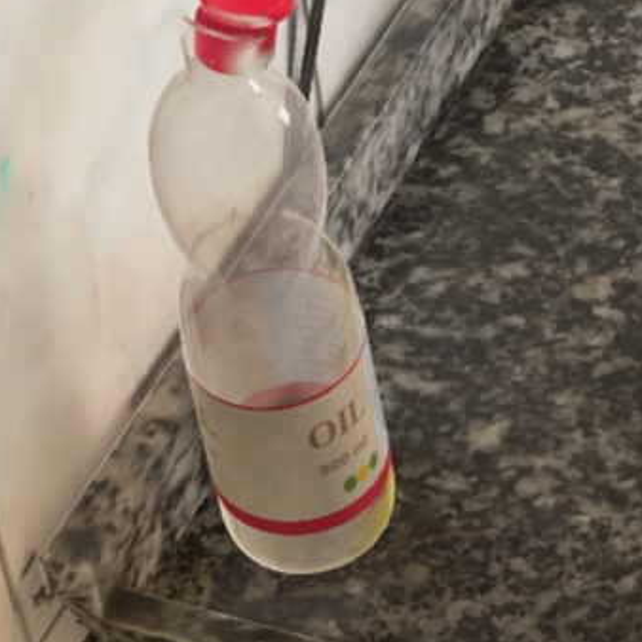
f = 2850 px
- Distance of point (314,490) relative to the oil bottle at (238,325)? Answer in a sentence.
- The estimated distance from point (314,490) to the oil bottle at (238,325) is 9.4 cm.
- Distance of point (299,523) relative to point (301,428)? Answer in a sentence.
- The estimated distance from point (299,523) to point (301,428) is 5.7 cm.
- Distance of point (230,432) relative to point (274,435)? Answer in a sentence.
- The estimated distance from point (230,432) to point (274,435) is 2.0 cm.
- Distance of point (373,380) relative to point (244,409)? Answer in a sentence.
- The estimated distance from point (373,380) to point (244,409) is 6.7 cm.
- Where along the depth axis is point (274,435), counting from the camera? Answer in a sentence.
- From the lens, point (274,435) is about 118.8 cm away.
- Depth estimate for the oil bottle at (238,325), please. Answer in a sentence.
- The photo places the oil bottle at (238,325) at a depth of 115.8 cm.
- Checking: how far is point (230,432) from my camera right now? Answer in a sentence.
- Along the camera's viewing axis, point (230,432) is 119.5 cm out.
